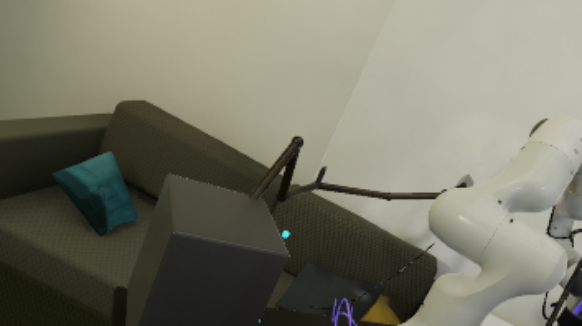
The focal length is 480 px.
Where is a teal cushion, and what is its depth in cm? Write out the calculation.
Pixel: (79, 181)
Endpoints: (82, 163), (111, 228)
Apparent size = √((111 − 82)² + (228 − 163)²) = 71 px
True size ≈ 23.5 cm
Depth = focal length × true size ÷ apparent size = 480 × 23.5 ÷ 71 = 158.9 cm
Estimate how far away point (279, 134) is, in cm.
196.7
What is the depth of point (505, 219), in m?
0.83
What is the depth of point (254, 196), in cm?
93.1
